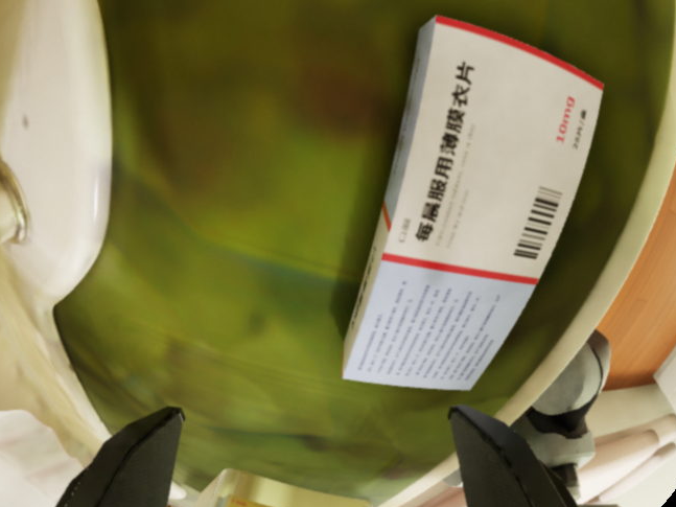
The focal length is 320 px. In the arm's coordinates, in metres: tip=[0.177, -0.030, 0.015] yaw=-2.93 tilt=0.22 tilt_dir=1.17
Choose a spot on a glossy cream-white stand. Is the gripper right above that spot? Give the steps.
Glossy cream-white stand: pixel (64, 184)
Spot straight below the gripper: (331, 301)
Offset right in the image ≈ -0.124 m
Offset up in the image ≈ 0.054 m
Image right, in the arm's axes = (cos(yaw), sin(yaw)) = (cos(-2.93), sin(-2.93)) = (-0.978, -0.210)
Image up, in the arm's axes = (-sin(yaw), cos(yaw)) = (0.210, -0.978)
Move = offset right × image right + offset up × image up = -0.124 × (-0.978, -0.210) + 0.054 × (0.210, -0.978) = (0.133, -0.027) m
New position = tip + move = (0.177, -0.030) + (0.133, -0.027) = (0.310, -0.057) m
Distance to move = √(0.133² + (-0.027)²) = 0.136 m
Lined up (within 0.02 m)? 0.136 ≥ 0.02, so no
